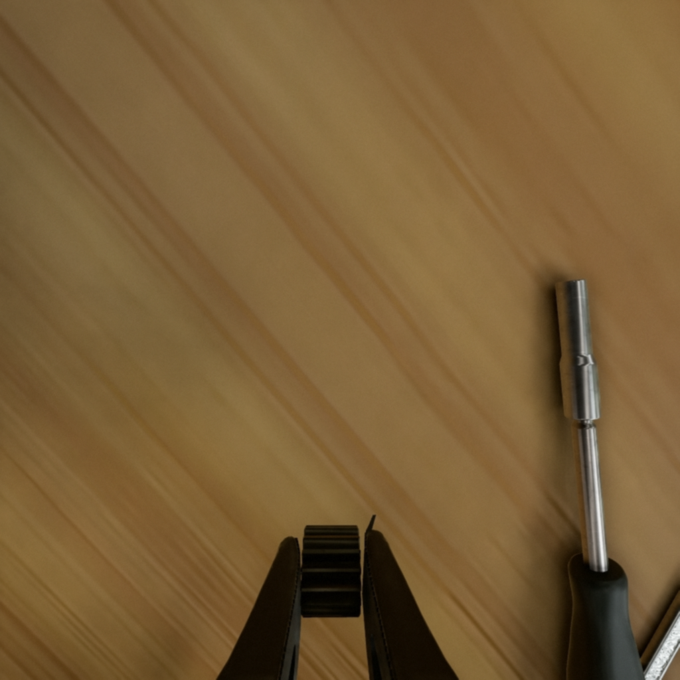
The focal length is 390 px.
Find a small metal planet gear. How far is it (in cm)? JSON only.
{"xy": [327, 589], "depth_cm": 8.2}
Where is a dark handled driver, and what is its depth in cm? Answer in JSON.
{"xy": [601, 612], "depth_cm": 13.9}
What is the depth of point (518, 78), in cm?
13.8
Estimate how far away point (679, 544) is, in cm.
15.8
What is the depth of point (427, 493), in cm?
15.5
